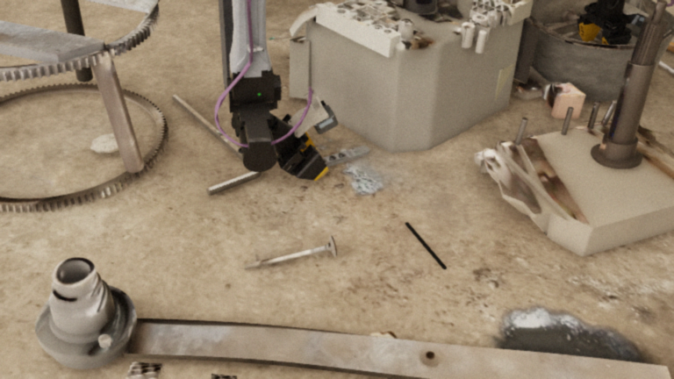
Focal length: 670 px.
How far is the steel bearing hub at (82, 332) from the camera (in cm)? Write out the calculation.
True size ≈ 12.8 cm
Edges: (70, 367), (101, 278)
Apparent size = √((101 − 70)² + (367 − 278)²) = 94 px
Depth = focal length × true size / apparent size = 670 × 12.8 / 94 = 91.2 cm
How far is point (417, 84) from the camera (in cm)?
124.0
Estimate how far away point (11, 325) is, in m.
0.944
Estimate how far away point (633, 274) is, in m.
1.086
